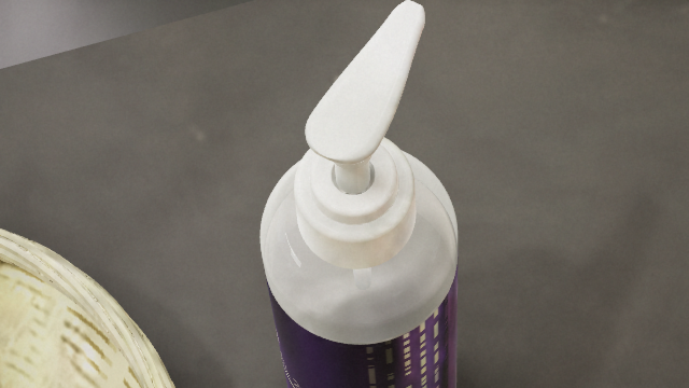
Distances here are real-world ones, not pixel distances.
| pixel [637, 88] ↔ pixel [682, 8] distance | 1.2 inches. |
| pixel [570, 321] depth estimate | 28.6 inches. |
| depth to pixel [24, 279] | 27.2 inches. |
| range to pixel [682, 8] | 30.1 inches. |
